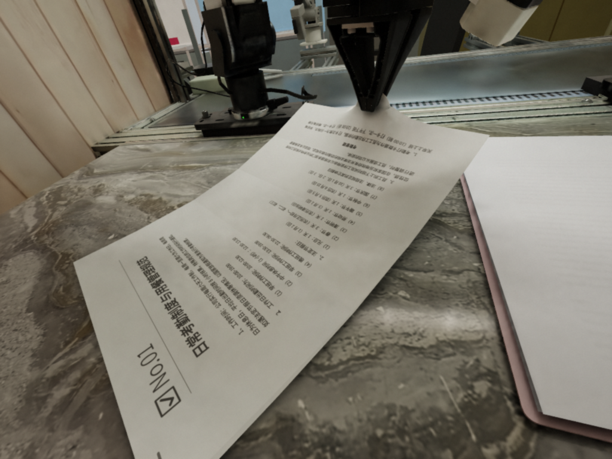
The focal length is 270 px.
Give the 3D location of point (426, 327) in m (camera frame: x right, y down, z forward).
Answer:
(0.069, 0.056, 0.153)

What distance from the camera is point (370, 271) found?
0.579 feet

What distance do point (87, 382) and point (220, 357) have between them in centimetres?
7.7

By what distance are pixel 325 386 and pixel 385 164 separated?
0.179 meters

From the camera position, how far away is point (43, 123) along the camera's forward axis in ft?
1.435

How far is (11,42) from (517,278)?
0.686 m

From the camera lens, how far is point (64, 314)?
19.3 cm

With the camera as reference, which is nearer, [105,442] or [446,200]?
[105,442]

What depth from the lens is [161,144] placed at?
0.465 m

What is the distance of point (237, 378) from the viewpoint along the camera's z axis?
0.141m

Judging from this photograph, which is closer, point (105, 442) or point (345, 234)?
point (105, 442)

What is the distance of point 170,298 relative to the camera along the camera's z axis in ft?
0.620

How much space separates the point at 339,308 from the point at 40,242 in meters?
0.309

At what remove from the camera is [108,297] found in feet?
0.646

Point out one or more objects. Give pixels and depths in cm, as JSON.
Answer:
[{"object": "pink folder", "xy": [526, 406], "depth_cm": 11.7}, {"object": "printed paper sheet", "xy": [250, 282], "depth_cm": 19.0}]

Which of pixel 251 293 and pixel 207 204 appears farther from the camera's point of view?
pixel 207 204

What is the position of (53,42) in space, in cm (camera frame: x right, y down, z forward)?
(-42.5, -31.5, 45.1)

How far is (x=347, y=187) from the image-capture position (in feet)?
0.765
